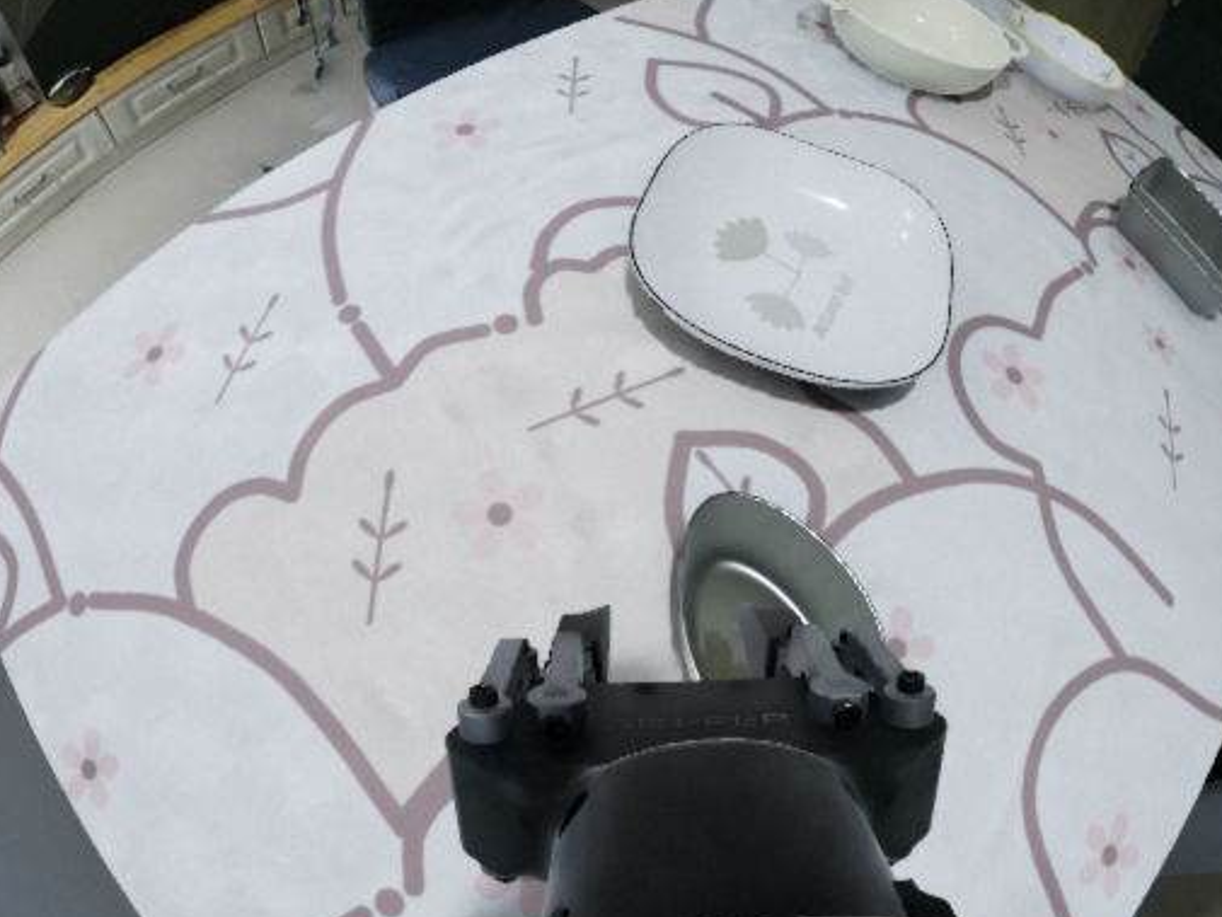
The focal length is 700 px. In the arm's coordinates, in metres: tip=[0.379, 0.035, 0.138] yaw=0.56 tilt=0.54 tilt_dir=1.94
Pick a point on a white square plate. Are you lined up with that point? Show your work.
White square plate: at (770, 221)
Where the gripper would land: (647, 649)
Error right in the image ≈ 0.082 m
Error up in the image ≈ 0.261 m
Image right, in the arm's axes = (cos(yaw), sin(yaw)) = (cos(0.56), sin(0.56)) = (0.847, 0.531)
Image up, in the arm's axes = (-sin(yaw), cos(yaw)) = (-0.531, 0.847)
Move = error right × image right + error up × image up = 0.082 × (0.847, 0.531) + 0.261 × (-0.531, 0.847) = (-0.069, 0.265) m
Goal = tip + move = (0.379, 0.035) + (-0.069, 0.265) = (0.310, 0.300) m
Length of the move = √((-0.069)² + 0.265²) = 0.274 m
Lined up (within 0.02 m)? 0.274 ≥ 0.02, so no
